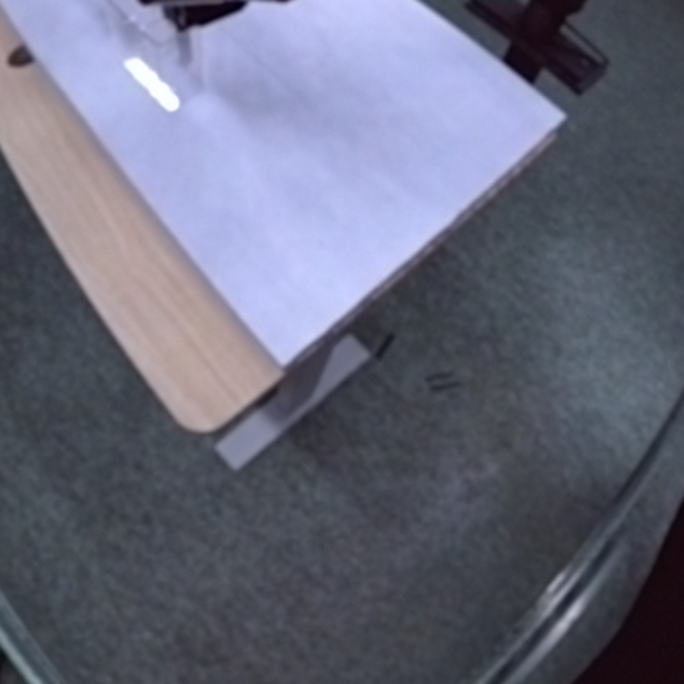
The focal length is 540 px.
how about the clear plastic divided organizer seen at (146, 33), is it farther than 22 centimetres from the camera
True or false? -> True.
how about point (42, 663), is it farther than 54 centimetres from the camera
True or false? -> True.
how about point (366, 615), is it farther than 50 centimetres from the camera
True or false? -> True.
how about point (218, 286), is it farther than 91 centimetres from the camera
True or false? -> False.
